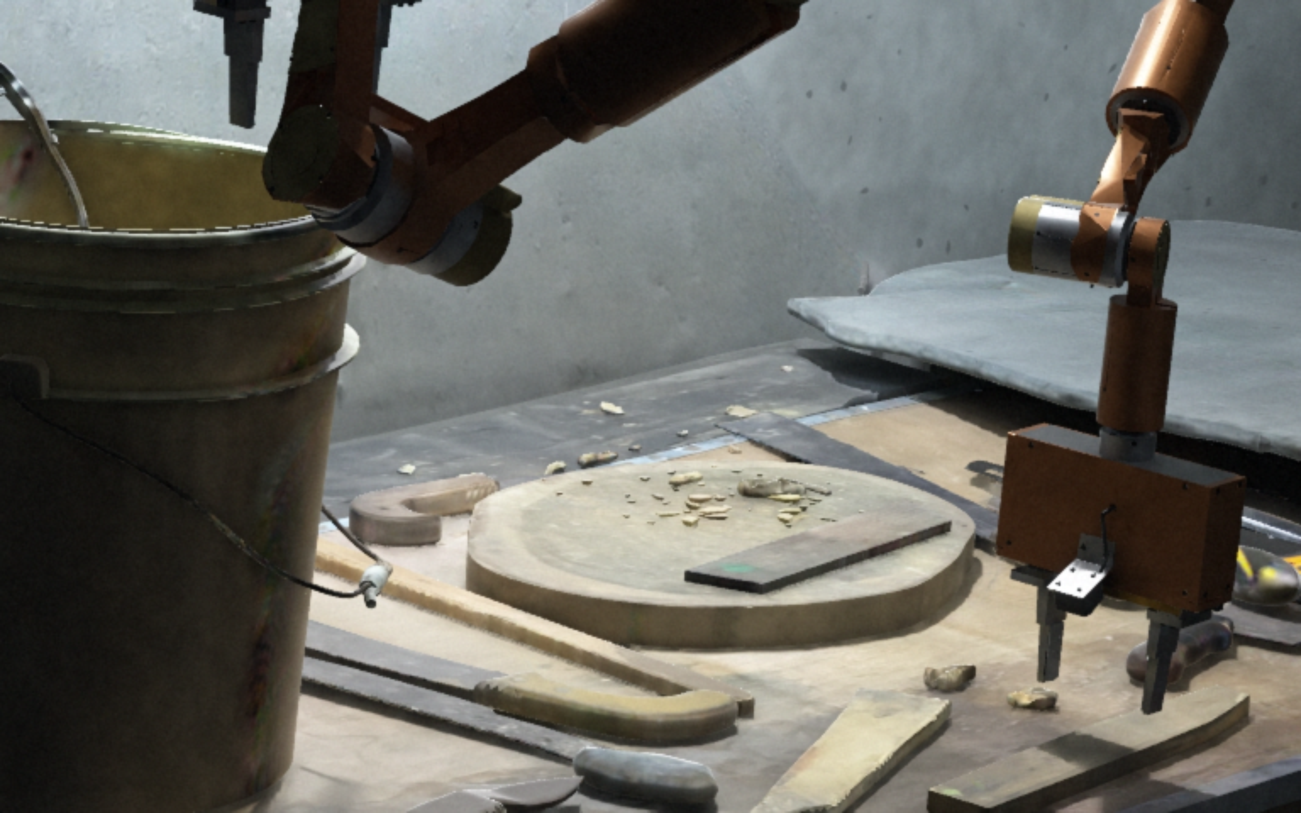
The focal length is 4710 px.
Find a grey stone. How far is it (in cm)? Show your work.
Location: (692, 779)
Endpoints: (572, 766), (716, 784)
Span in the image = sqrt((716 - 572)^2 + (784 - 766)^2) = 145 px
True span ≈ 9.2 cm
Distance = focal length * true span / span in the image = 4710 * 9.2 / 145 = 298.8 cm
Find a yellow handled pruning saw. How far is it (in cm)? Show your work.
Location: (546, 693)
Endpoints: (328, 655), (731, 725)
Span in the image = sqrt((731 - 328)^2 + (725 - 655)^2) = 409 px
True span ≈ 28.4 cm
Distance = focal length * true span / span in the image = 4710 * 28.4 / 409 = 327.1 cm
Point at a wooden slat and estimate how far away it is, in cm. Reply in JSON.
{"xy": [817, 546], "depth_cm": 337.4}
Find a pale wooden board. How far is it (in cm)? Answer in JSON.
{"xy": [830, 779], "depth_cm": 296.1}
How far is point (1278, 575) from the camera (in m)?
3.39
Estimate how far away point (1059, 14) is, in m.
4.31
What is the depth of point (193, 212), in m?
3.02
